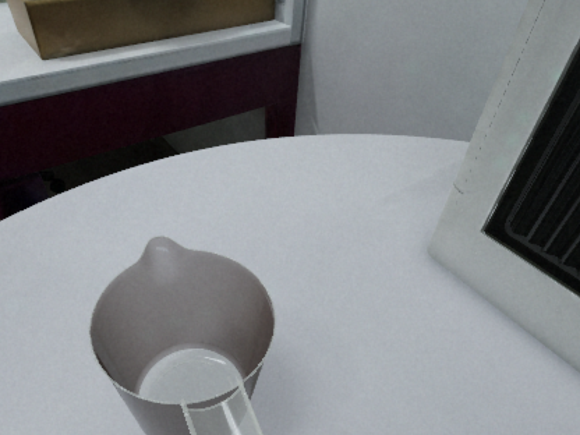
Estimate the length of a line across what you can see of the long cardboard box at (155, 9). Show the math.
Real span ≈ 46.2 cm
Opposite edges: (14, 21), (275, 0)
Span in the image = √((275 − 14)² + (21 − 0)²) = 262 px
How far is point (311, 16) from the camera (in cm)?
80.2
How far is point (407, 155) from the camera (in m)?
0.463
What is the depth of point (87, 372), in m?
0.262
